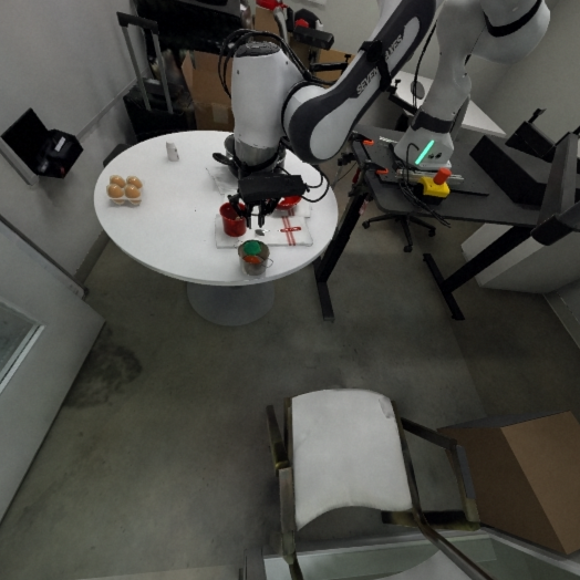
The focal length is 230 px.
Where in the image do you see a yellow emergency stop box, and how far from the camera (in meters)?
(427, 195), 0.718 meters

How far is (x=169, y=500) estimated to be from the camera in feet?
3.11

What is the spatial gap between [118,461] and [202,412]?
339 mm

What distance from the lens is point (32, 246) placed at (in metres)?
1.02

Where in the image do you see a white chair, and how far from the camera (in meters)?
(325,446), 0.793 meters

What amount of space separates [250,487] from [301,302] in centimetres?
94.8

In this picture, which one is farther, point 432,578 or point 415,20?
point 432,578

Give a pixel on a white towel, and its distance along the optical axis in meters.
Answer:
(226,177), 0.945 meters

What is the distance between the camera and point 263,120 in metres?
0.39

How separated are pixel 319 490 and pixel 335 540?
44.6cm

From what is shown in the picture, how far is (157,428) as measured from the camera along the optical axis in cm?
105.9

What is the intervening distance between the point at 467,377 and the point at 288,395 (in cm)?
115.2

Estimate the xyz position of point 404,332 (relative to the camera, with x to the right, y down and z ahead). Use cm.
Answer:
(78.1, 27.8, 151.8)

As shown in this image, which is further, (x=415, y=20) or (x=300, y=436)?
(x=300, y=436)

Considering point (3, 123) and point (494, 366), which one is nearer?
point (3, 123)

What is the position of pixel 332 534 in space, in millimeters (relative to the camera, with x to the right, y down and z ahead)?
(183, 1004, 965)

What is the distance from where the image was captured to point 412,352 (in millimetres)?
1451

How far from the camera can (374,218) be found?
6.399ft

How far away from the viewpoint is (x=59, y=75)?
3.435 ft

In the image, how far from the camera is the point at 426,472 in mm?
1127
